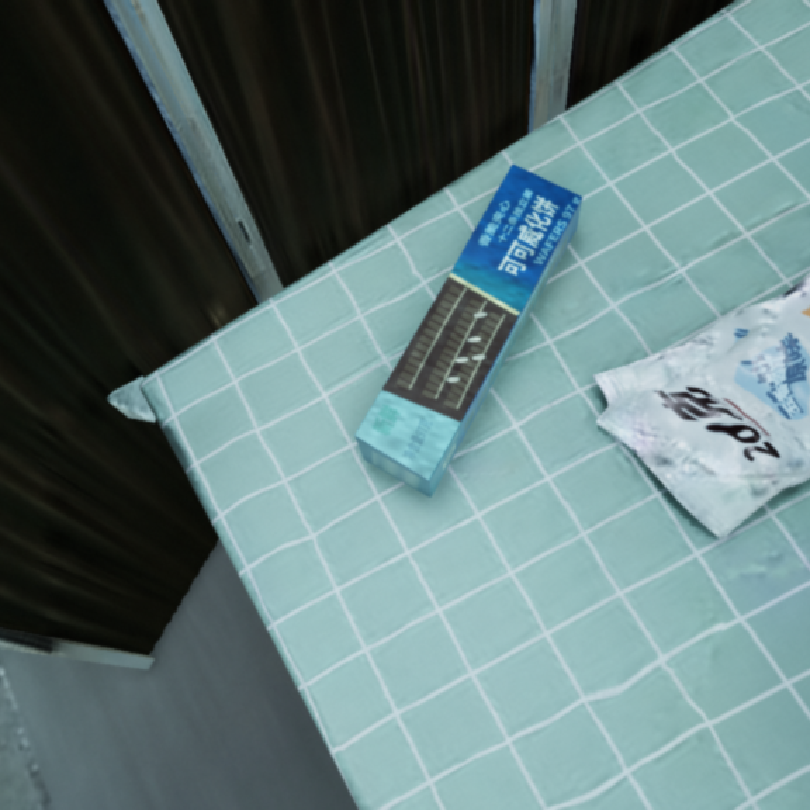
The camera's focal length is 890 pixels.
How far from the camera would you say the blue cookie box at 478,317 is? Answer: 51.9 centimetres
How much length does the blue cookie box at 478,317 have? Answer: 20.7 centimetres
